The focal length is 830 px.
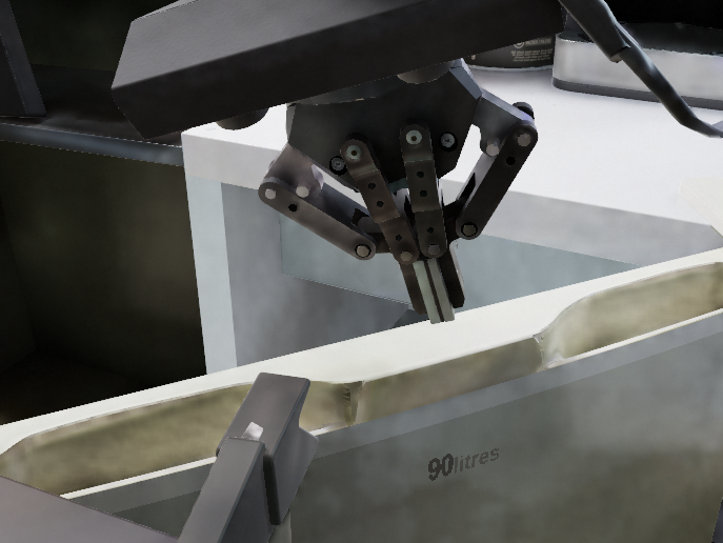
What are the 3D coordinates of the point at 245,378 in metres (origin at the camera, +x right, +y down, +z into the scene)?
(-0.055, 0.051, 0.400)

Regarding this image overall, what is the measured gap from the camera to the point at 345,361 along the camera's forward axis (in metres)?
0.412

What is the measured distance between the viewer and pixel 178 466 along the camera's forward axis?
1.234 feet

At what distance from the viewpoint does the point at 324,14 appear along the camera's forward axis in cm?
23.5

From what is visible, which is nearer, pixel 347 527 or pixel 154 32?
pixel 154 32

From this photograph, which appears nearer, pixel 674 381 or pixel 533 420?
pixel 533 420

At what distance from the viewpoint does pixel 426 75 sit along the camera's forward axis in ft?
0.833

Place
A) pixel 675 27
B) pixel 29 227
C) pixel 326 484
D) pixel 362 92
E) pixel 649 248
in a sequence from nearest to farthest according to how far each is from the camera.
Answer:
1. pixel 362 92
2. pixel 326 484
3. pixel 649 248
4. pixel 675 27
5. pixel 29 227

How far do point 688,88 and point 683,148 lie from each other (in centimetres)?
12.2

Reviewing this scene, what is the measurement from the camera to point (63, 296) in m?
1.735

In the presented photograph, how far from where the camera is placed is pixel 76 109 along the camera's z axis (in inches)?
47.21

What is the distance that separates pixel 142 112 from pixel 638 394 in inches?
13.78

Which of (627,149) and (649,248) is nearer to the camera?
(649,248)

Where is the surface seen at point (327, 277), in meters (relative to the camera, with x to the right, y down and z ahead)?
(-0.033, 0.006, 0.824)

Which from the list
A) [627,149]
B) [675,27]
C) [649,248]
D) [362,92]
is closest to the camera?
[362,92]

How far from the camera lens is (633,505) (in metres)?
0.535

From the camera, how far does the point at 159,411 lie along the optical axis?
38.6 centimetres

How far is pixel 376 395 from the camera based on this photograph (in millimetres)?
402

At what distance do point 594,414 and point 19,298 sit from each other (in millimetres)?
1570

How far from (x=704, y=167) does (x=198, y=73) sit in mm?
505

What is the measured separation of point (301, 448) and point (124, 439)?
0.180 m

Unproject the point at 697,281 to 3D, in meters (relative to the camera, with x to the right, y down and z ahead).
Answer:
(0.205, 0.006, 0.504)

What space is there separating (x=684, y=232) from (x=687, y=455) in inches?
5.79
